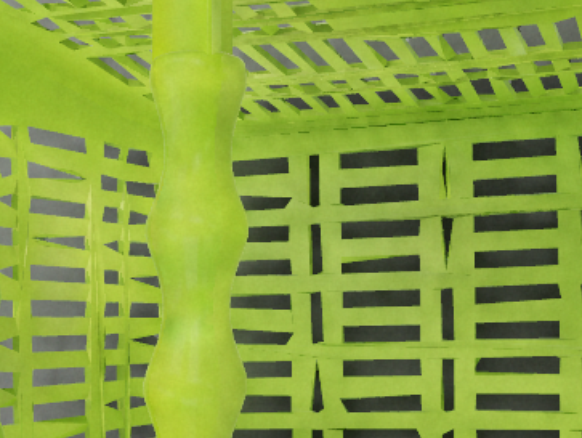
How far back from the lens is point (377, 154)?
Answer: ~18.7in
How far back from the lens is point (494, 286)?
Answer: ~17.9in
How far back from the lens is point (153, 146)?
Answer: ~19.0in
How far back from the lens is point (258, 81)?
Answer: ~16.9in
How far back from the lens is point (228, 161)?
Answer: ~5.7in
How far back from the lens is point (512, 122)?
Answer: ~17.8in
